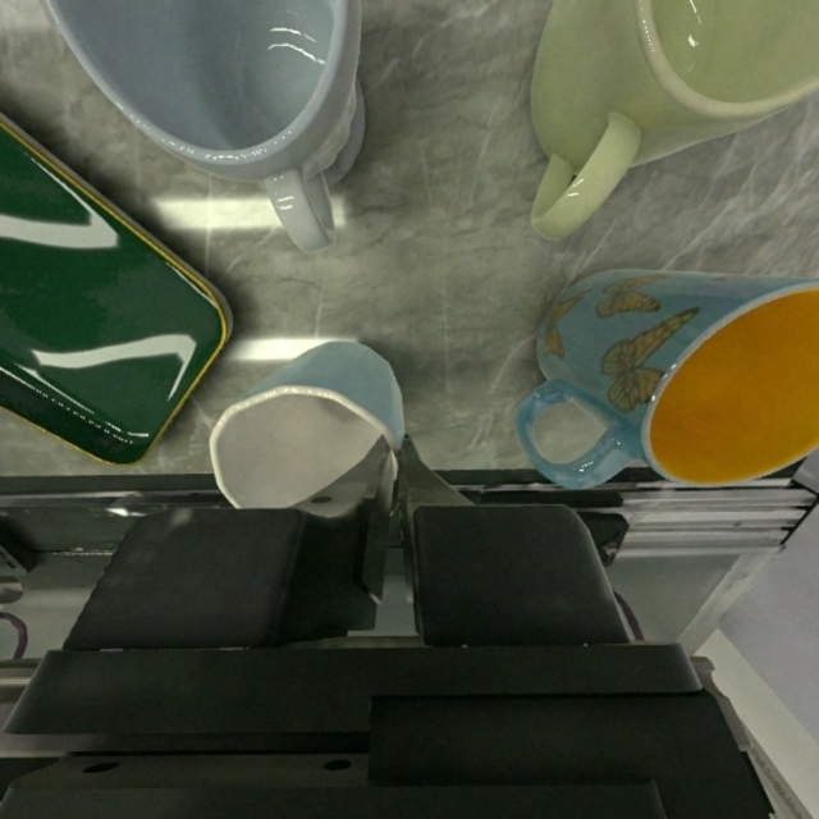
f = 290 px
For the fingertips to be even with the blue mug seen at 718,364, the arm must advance 3.8 centimetres.
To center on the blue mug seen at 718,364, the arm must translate right.
